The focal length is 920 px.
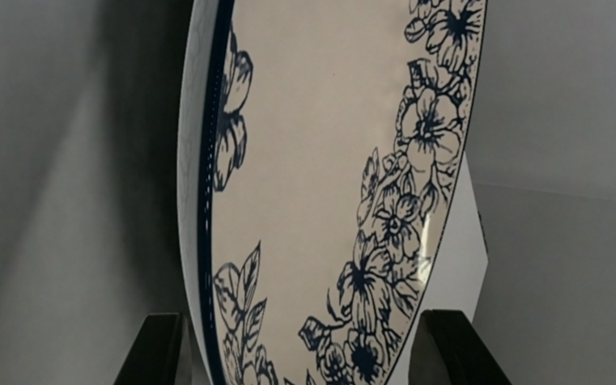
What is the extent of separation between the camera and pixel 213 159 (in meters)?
0.162

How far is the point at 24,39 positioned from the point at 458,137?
232mm

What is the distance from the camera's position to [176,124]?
20.7 centimetres

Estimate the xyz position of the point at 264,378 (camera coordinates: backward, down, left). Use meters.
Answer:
(-0.244, 0.049, 0.012)

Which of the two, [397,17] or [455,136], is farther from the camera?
[455,136]

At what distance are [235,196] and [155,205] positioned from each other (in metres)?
0.021

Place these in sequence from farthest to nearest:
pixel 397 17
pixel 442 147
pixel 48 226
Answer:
pixel 442 147 > pixel 397 17 > pixel 48 226

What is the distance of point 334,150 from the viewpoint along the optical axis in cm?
27.5

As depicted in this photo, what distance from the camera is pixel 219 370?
183mm

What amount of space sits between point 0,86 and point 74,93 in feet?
0.068

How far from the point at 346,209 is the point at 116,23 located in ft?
0.431

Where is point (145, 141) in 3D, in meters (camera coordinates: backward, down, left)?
(-0.195, -0.011, 0.035)

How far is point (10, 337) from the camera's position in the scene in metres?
0.163

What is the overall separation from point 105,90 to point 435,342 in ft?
0.291

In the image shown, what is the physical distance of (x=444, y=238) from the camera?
50.3cm

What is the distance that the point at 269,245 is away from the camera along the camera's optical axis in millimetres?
240

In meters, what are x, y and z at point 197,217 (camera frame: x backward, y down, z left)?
(-0.165, 0.005, 0.020)

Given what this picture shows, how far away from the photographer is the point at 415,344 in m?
0.131

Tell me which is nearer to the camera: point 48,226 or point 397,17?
point 48,226

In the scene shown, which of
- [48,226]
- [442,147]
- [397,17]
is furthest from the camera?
[442,147]

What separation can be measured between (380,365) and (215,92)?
177 millimetres

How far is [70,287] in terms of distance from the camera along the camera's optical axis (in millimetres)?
178

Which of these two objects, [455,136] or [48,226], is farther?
[455,136]
